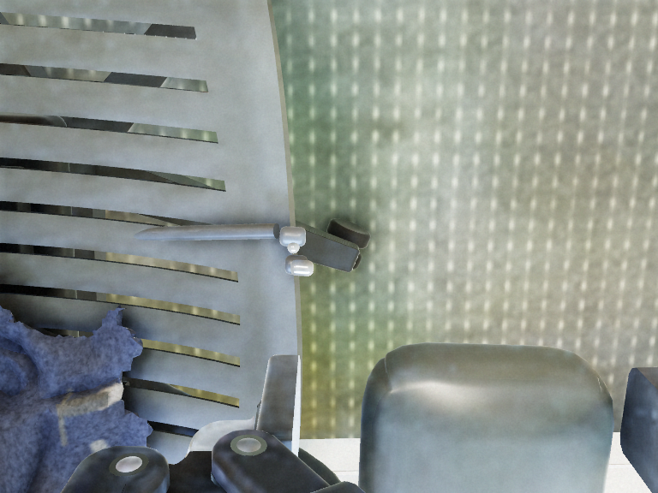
- Given 510 millimetres, is pixel <378, 198> nearer the camera than that?
[a] Yes
[b] No
- b
- Given 460 millimetres, is pixel <512, 335> nearer the camera than that?
[a] Yes
[b] No
- b
- Given 700 millimetres, is pixel <77, 97> nearer the camera than that?
[a] No
[b] Yes
- b
- Given 200 millimetres, is pixel <43, 7> nearer the camera than that?
[a] No
[b] Yes
- a
- Given 400 millimetres, is pixel <421, 104> nearer the camera than that?
[a] No
[b] Yes
- a
- Given 1000 millimetres, is pixel <298, 151> nearer the camera than that?
[a] No
[b] Yes
- b
- If I'm looking through this camera, how far away is pixel <321, 58>?
[a] 1281 millimetres
[b] 759 millimetres
- b
